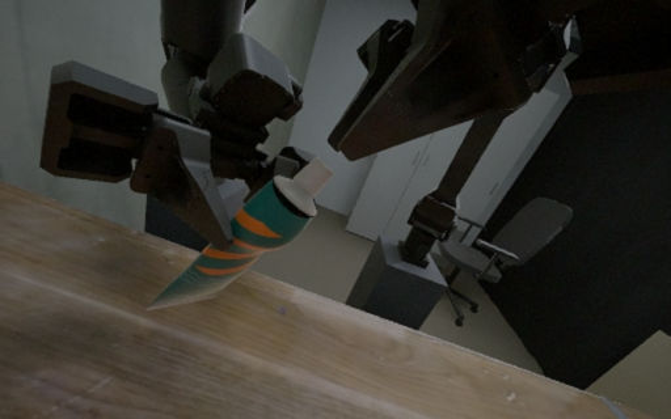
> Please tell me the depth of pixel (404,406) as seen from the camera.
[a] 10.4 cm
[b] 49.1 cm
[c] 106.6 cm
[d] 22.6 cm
d
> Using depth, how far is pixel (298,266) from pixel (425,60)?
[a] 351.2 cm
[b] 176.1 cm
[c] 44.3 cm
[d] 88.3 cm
b
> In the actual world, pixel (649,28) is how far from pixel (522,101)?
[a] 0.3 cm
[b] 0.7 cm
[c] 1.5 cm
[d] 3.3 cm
d
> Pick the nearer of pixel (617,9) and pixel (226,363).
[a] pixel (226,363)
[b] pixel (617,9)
b
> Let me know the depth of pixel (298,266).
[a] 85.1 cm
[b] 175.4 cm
b
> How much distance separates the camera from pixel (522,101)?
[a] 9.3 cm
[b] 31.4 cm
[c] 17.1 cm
a
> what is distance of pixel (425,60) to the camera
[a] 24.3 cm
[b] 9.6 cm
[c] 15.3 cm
b
